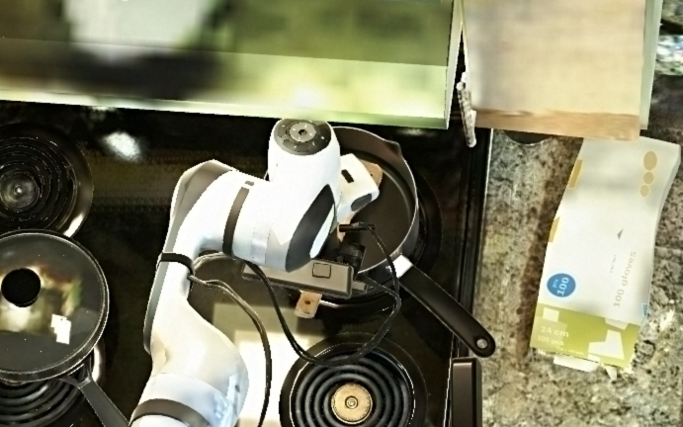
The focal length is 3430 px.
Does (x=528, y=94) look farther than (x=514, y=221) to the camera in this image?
No

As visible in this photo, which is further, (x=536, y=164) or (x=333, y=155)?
(x=536, y=164)

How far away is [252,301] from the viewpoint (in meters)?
4.505

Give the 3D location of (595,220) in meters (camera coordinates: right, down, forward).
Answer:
(0.334, 0.010, 4.511)

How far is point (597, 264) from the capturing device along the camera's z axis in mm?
4494

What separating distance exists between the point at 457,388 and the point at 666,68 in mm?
785

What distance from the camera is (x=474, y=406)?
3.990 meters

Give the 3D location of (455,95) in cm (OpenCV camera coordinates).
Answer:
(15.1, -15.7, 456.5)

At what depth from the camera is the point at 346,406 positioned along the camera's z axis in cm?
443.8

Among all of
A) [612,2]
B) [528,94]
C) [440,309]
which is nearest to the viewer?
[612,2]

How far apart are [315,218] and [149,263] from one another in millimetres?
582

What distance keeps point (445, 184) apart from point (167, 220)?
371mm

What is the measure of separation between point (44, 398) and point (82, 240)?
22.5cm

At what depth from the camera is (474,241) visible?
4.505 meters

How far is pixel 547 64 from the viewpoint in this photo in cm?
377.4

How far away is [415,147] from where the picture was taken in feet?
14.966

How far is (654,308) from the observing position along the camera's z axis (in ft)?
14.840
